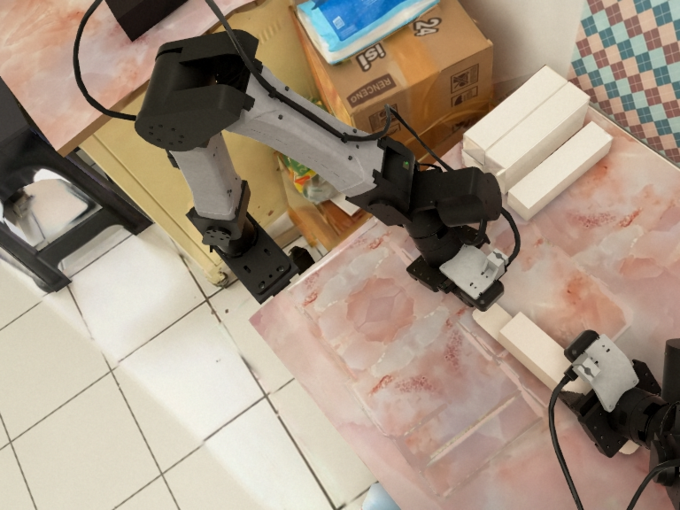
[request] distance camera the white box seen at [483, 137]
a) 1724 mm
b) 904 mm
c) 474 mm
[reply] b
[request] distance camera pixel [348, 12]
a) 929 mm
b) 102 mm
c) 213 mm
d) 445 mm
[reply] a
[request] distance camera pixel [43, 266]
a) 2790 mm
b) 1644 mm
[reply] b
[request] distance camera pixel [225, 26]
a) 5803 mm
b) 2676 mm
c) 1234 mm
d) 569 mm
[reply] d
